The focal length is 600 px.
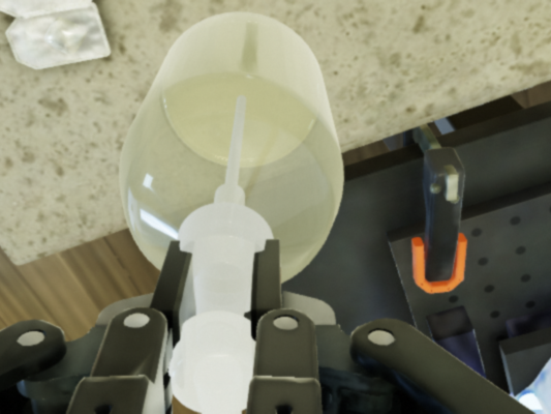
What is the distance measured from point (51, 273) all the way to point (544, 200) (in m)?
1.322

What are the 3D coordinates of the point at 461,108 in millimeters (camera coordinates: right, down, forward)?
(114, -60, 366)

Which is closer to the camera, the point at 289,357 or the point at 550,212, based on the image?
the point at 289,357

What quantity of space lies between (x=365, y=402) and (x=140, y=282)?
1.432 metres

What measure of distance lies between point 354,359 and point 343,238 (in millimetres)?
298

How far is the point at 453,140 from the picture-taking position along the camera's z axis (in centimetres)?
38.4

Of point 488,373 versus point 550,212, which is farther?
point 488,373

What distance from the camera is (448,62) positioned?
351 mm

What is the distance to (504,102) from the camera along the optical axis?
0.692 metres

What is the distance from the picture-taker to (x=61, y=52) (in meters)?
0.333

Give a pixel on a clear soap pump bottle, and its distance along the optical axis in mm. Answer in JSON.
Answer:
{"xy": [202, 136], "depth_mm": 169}

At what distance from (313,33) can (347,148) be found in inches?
3.01

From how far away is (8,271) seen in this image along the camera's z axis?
4.810ft

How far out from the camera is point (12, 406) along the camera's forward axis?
12.2cm

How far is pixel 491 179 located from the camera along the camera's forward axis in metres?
0.390

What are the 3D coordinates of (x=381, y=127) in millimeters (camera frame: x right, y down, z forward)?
(66, -49, 371)

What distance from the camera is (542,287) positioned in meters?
0.421

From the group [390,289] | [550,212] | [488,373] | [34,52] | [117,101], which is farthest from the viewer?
[488,373]
